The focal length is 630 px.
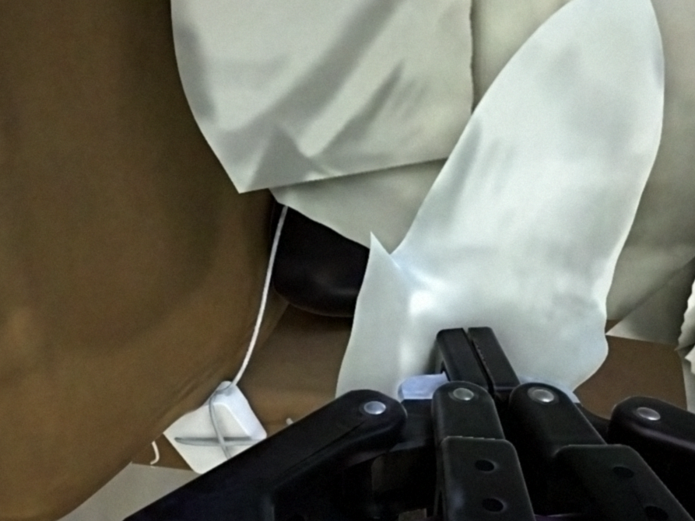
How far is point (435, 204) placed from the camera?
162 millimetres

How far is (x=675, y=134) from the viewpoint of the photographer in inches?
7.89

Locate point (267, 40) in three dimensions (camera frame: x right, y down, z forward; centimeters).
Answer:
(-2.6, -7.1, 20.1)

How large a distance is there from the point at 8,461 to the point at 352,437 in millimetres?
354

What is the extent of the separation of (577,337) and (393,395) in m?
0.054

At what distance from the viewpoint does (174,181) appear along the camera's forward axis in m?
0.423

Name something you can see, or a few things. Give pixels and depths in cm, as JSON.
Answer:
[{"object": "white cable", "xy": [267, 281], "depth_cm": 53.3}]

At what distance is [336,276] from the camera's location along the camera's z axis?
1.990 feet

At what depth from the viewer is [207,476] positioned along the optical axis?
98 millimetres

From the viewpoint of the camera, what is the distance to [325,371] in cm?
57.8

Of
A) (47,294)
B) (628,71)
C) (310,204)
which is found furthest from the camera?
(47,294)

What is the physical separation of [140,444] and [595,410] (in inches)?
14.65

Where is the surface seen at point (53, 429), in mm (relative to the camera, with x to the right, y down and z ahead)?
(-184, 106, 387)

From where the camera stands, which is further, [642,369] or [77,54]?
[642,369]

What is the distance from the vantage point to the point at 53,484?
0.402 meters

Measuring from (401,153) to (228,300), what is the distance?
340mm

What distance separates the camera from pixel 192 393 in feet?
1.664

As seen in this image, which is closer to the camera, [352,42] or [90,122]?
[352,42]
